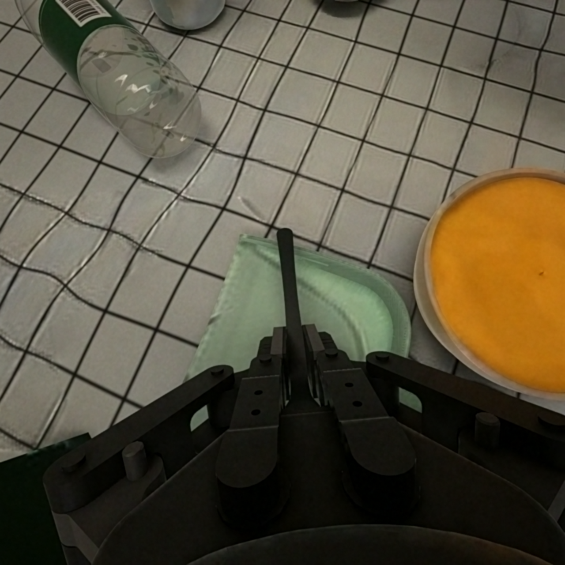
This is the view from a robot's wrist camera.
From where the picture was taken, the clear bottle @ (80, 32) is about 0.185 m away.
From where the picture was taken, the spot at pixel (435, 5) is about 0.264 m away.
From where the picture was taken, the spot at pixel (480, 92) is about 0.238 m away.
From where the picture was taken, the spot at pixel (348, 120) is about 0.234 m away.
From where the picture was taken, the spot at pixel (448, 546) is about 0.024 m away.
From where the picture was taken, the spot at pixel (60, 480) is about 0.065 m away.
